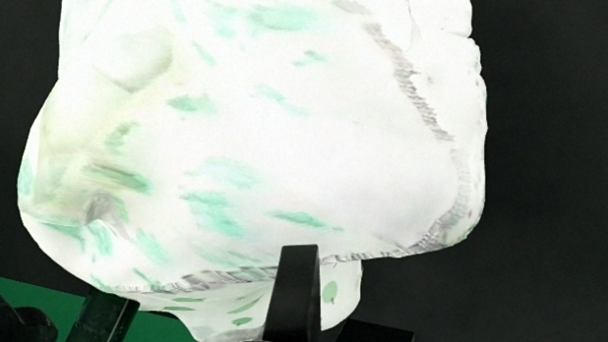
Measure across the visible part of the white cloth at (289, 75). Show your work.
Real span ≈ 14.9 cm
Endpoints: (60, 30), (485, 115)
Span in the image = √((485 - 60)² + (115 - 30)²) = 433 px
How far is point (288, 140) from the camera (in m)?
0.238
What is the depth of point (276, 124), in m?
0.236
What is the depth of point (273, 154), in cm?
24.2
